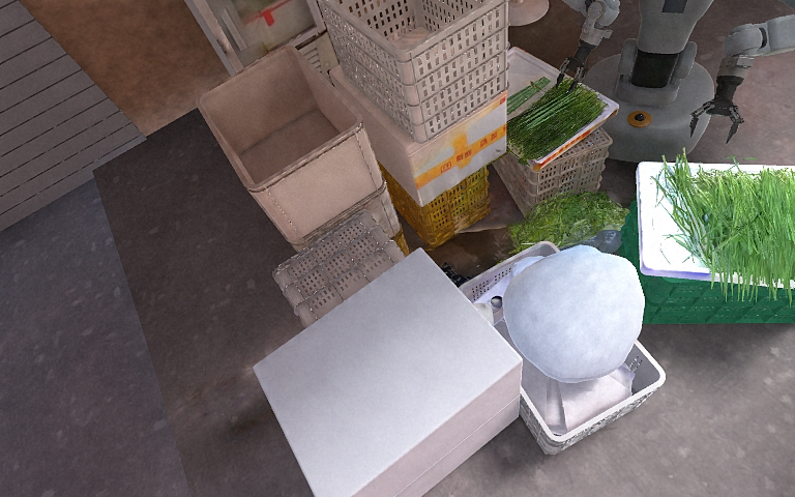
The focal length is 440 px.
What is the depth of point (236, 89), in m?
1.65
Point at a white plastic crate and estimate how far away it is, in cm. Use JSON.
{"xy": [651, 381], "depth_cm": 144.3}
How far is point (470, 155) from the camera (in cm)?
172.4
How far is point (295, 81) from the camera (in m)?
1.75
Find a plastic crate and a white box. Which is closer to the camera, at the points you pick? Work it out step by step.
Plastic crate: at (423, 67), depth: about 127.9 cm
White box: at (367, 404), depth: about 111.5 cm
Comparison: 111.5 < 127.9
Closer: white box
